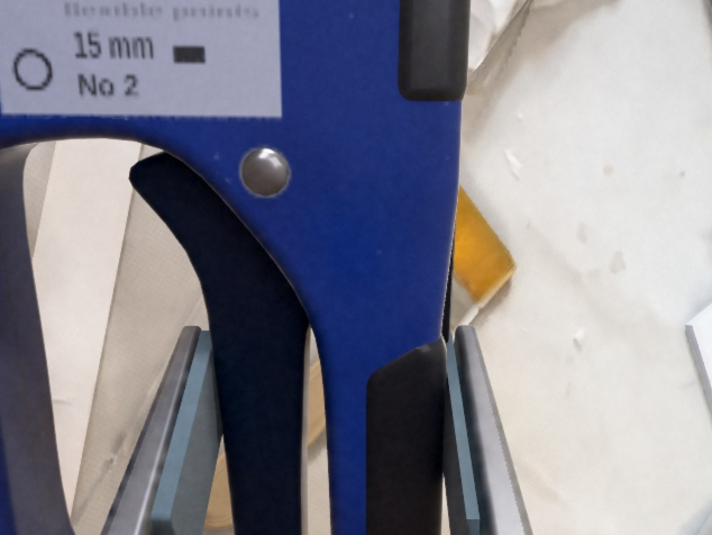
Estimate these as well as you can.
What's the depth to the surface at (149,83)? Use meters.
approx. 0.113 m
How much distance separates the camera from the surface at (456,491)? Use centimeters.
approx. 11.7 cm
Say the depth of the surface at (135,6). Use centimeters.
approx. 11.0 cm
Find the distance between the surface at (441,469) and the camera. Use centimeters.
approx. 13.3 cm
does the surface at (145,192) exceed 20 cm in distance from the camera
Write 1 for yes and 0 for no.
0
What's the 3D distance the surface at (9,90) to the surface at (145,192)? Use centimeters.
approx. 2.6 cm
